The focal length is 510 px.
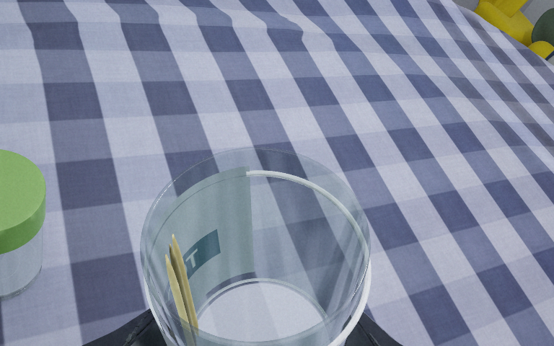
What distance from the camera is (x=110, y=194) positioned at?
35.6 centimetres

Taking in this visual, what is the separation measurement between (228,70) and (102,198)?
0.19 meters

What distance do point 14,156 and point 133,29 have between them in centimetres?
25.0

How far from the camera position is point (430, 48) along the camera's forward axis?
0.67 meters

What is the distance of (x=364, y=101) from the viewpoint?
1.721 ft

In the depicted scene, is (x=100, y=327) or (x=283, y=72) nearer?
(x=100, y=327)

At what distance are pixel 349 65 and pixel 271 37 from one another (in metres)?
0.09

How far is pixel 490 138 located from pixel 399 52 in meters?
0.15

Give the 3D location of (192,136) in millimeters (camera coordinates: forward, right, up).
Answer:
(416, -69, 30)

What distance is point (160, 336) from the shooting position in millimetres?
122

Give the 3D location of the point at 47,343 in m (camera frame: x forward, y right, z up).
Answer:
(0.284, -0.128, -0.095)

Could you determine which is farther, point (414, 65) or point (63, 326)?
point (414, 65)

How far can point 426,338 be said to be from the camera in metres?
0.37

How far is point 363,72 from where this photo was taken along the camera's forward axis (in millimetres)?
558

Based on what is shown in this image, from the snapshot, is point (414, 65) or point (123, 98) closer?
point (123, 98)

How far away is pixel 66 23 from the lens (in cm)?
45.3

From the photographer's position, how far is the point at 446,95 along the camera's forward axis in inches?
23.11
